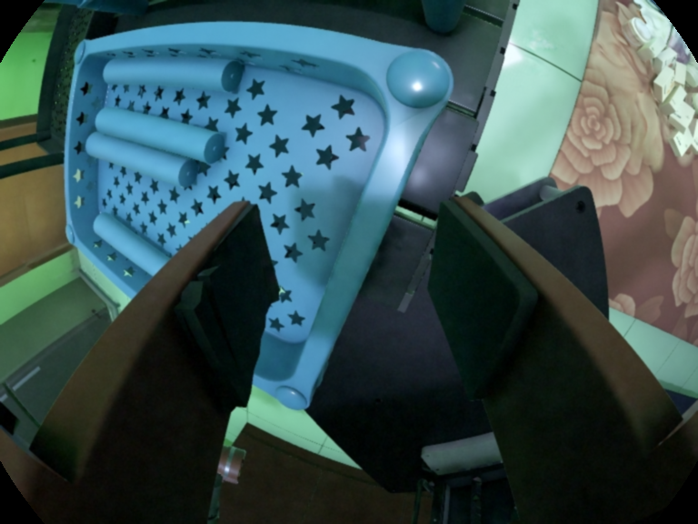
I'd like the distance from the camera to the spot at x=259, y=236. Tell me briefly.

Roughly 6 cm.

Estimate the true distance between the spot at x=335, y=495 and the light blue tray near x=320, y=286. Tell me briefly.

Around 133 cm.

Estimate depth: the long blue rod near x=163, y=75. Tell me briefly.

About 11 cm from the camera.

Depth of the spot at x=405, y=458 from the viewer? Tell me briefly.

It's roughly 40 cm from the lens.

